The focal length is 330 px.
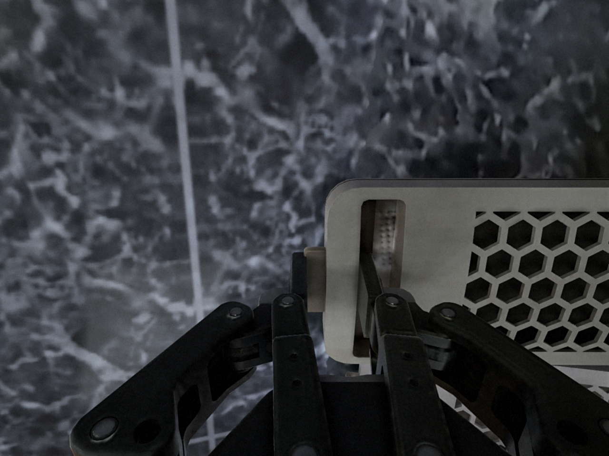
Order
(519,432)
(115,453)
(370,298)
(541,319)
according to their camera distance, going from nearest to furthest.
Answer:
(115,453), (519,432), (370,298), (541,319)

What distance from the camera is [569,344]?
6.52 inches

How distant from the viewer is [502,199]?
0.142 m

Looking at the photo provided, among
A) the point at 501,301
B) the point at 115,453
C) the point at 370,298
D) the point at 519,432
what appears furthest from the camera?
the point at 501,301

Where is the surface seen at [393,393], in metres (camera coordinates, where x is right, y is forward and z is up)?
(0.022, 0.081, -0.040)

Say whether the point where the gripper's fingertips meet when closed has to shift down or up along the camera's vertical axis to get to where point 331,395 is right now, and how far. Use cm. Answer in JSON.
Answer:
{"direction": "down", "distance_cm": 2.4}

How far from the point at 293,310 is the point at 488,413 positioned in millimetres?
68

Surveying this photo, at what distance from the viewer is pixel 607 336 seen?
185 millimetres

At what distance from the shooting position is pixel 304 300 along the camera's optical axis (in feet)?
0.424

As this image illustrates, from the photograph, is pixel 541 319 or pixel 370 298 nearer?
pixel 370 298

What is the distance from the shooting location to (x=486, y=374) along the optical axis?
0.101 meters

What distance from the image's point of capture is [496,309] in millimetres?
179

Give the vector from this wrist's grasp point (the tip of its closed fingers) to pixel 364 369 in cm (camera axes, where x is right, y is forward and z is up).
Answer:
(2.8, 6.1, -7.6)

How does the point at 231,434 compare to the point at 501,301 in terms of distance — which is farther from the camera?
the point at 501,301

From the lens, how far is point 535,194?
14.2 centimetres

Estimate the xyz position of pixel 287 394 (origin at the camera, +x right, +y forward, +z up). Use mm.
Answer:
(-4, 80, -40)

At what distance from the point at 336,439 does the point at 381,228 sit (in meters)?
0.101

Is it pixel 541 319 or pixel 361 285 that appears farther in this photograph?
pixel 541 319

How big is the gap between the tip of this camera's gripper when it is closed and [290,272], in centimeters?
2.7

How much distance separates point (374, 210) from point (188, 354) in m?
0.101

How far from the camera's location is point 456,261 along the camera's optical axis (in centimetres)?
14.9

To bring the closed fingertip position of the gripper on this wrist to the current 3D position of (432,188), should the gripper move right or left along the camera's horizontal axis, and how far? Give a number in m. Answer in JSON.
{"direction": "right", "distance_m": 0.041}

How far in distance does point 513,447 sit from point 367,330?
0.057 m

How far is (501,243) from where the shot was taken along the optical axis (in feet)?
0.479

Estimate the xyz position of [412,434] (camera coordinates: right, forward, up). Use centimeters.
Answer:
(2.3, 7.1, -4.4)

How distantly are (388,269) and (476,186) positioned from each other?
55 mm

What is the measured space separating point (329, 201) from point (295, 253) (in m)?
0.029
